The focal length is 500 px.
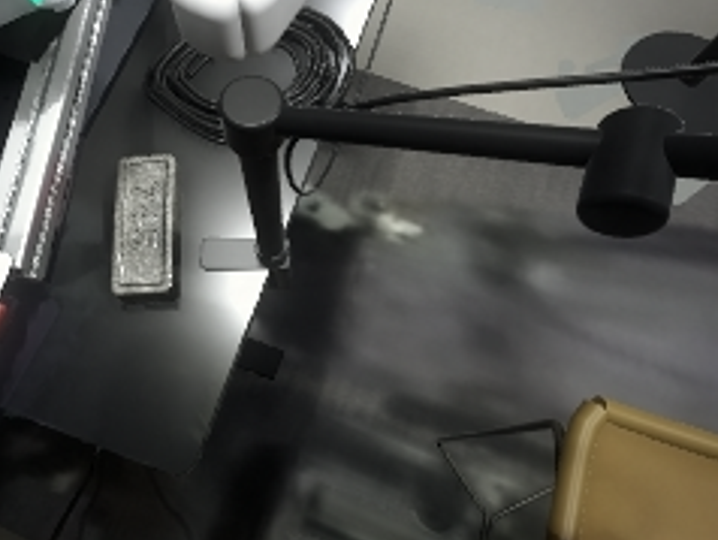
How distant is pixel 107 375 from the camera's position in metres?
0.38

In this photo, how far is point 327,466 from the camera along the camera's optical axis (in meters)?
1.17

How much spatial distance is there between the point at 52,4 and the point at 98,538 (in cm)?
110.7

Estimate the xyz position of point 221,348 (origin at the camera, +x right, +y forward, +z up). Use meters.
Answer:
(-0.117, 0.398, -0.065)

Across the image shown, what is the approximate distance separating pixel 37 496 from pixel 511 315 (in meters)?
1.22

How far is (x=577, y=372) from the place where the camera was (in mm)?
1322

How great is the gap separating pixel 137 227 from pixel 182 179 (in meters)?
0.07

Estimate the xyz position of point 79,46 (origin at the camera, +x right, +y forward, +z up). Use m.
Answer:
(-0.255, 0.417, 0.200)

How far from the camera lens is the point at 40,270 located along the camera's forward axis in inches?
14.82

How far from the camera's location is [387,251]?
1.36m

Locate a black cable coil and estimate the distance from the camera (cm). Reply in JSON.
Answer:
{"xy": [318, 37], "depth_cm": 48.5}

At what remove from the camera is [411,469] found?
119.3 centimetres

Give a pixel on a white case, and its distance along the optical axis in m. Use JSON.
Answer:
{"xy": [239, 10], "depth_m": 0.405}

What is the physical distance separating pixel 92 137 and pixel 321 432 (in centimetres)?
92.1

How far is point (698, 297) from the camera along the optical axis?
1431 millimetres

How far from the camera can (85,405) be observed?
0.37m
